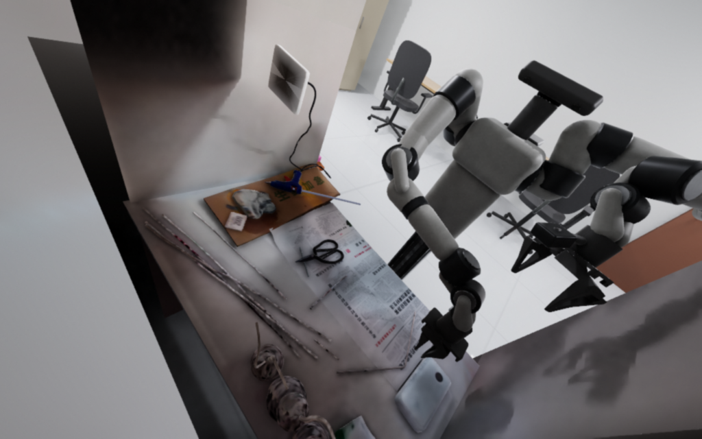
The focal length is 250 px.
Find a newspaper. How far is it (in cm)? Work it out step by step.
Position in the image: (363, 299)
Endpoints: (300, 216), (420, 359)
Apparent span = sqrt((420 - 300)^2 + (359 - 216)^2) = 187 px
Physical span ≈ 53.9 cm
Depth = focal length * physical span / apparent span = 250 * 53.9 / 187 = 72.1 cm
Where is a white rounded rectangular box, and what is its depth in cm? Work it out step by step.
Position in the image: (431, 384)
Endpoints: (405, 418), (442, 370)
Apparent span = sqrt((442 - 405)^2 + (418 - 370)^2) = 61 px
Physical span ≈ 14.7 cm
Depth = focal length * physical span / apparent span = 250 * 14.7 / 61 = 60.2 cm
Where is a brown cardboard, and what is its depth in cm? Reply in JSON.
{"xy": [288, 205], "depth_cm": 81.4}
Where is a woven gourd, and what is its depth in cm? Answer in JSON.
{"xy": [280, 403], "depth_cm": 40.7}
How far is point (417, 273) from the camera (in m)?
1.921
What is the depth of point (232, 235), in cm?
66.5
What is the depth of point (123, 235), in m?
1.285
